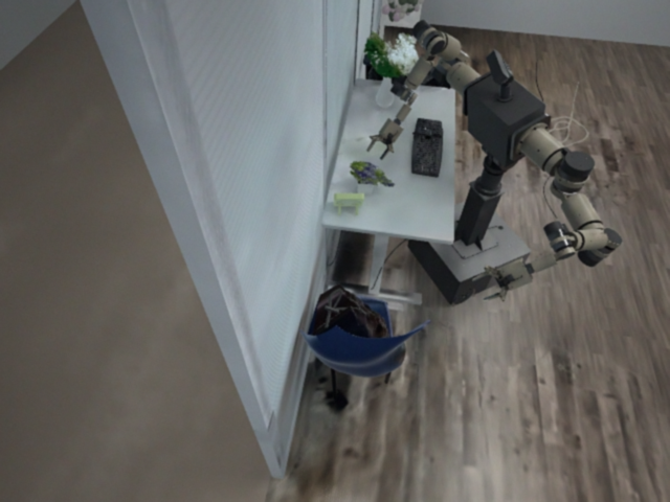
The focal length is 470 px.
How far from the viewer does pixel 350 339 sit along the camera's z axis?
5.799 ft

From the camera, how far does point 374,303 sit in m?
2.38

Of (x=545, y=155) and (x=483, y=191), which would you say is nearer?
(x=545, y=155)

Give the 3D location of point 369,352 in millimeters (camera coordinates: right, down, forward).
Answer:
(130, 389, 1775)

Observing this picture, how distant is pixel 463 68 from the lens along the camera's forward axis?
2.15 metres

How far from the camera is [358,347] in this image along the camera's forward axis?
176.3cm

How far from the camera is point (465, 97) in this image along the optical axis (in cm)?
209.3

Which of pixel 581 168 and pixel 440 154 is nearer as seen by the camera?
pixel 581 168

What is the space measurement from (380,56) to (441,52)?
49.5cm

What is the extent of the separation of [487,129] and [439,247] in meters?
0.83

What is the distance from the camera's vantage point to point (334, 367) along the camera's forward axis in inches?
78.82

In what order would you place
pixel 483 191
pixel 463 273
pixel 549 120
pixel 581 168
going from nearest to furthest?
pixel 581 168
pixel 549 120
pixel 483 191
pixel 463 273

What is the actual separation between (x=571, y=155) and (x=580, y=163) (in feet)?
0.17

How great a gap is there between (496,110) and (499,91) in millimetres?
80

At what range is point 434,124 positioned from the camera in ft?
8.39

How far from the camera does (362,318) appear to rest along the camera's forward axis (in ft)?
6.63

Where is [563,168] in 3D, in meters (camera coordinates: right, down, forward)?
(0.864, -0.311, 1.760)
